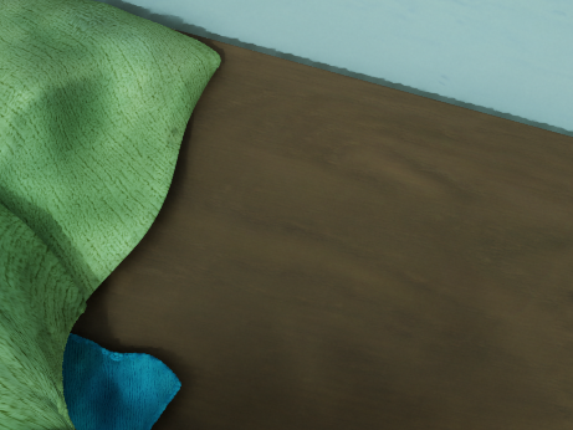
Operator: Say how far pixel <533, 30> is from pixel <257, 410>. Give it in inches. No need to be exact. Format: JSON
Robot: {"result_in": 11}
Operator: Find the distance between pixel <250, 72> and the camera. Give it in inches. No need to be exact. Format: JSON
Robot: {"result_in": 26}
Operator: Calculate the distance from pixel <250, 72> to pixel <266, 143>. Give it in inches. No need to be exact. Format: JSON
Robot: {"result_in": 2}
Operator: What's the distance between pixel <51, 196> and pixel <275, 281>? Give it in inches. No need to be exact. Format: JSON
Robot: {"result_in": 6}
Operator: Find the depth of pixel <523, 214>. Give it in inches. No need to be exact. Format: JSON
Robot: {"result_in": 27}
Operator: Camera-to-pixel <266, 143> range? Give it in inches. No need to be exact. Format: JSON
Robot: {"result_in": 25}
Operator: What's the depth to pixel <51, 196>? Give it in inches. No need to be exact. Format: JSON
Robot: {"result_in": 22}
